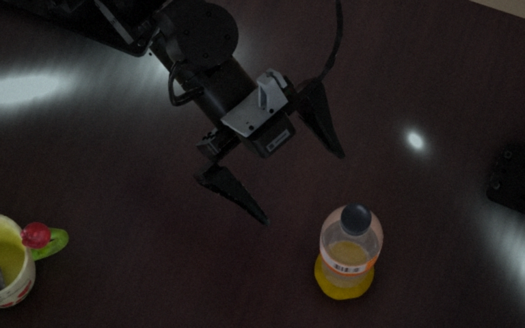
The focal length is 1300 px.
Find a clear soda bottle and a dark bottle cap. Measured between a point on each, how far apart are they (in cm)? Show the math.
Clear soda bottle: at (334, 269), depth ≈ 129.8 cm
Dark bottle cap: at (357, 218), depth ≈ 120.6 cm
Offset across the image ≈ 5.7 cm
Depth offset = 129.8 − 120.6 = 9.2 cm
Total distance = √(offset across the image² + depth offset²) = √(5.7² + 9.2²) = 10.8 cm
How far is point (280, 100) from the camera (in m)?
1.17
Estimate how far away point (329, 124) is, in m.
1.26
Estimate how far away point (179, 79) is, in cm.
123.5
